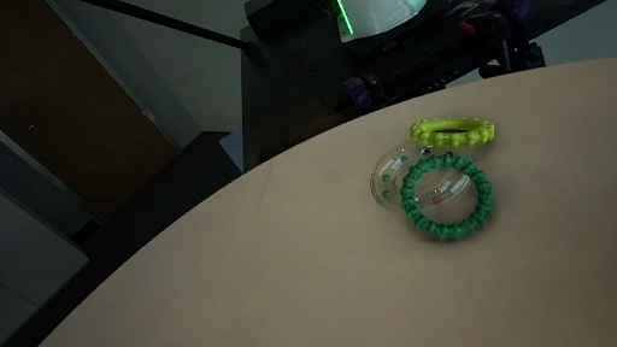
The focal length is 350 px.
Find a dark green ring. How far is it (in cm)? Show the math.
Location: (479, 217)
Opposite edges: (401, 200), (491, 192)
Span in the image = √((491 - 401)² + (200 - 192)²) = 90 px
Physical span ≈ 6.1 cm
Distance = focal length × physical span / span in the image = 350 × 6.1 / 90 = 23.7 cm
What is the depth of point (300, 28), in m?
1.088
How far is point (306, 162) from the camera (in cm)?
41.0
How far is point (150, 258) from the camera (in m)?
0.416
